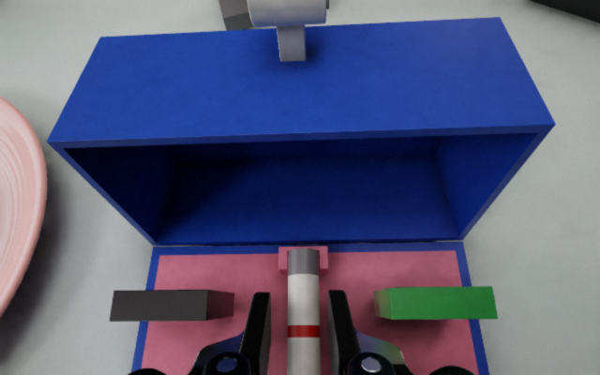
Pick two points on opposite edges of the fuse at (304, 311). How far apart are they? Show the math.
Actual size ≈ 1.2 cm
Endpoints: (288, 311), (319, 311)
Apparent size = 319 - 288 = 31 px
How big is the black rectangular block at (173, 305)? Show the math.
Actual size ≈ 4.2 cm
Endpoints: (111, 305), (233, 305)
Apparent size = 233 - 111 = 122 px
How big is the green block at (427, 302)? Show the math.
Actual size ≈ 4.0 cm
Endpoints: (374, 303), (494, 302)
Apparent size = sqrt((494 - 374)^2 + (303 - 302)^2) = 120 px
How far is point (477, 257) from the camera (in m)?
0.167
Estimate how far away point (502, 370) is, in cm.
14.7
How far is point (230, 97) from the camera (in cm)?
10.2
